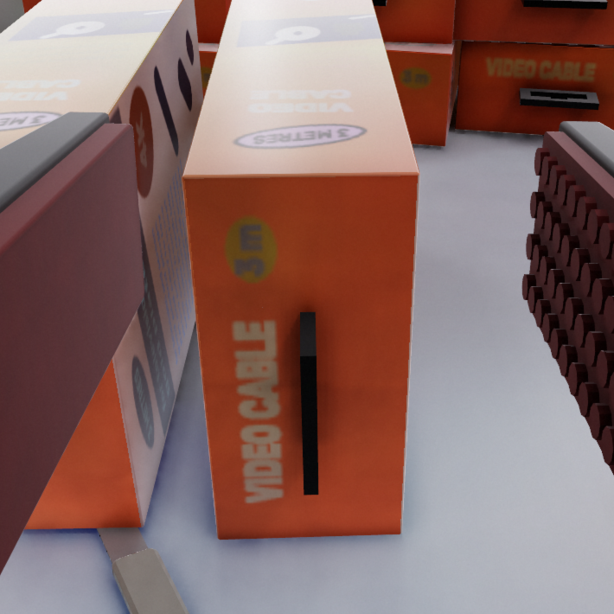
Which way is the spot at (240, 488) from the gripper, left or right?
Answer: Left
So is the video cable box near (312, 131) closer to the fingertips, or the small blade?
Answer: The video cable box
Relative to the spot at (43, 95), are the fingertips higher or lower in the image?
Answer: Lower
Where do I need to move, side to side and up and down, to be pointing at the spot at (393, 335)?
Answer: Right: 12 mm; down: 50 mm
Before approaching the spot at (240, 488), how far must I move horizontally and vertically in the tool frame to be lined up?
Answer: Left: 23 mm; down: 92 mm
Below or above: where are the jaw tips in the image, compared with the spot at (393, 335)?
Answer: Above
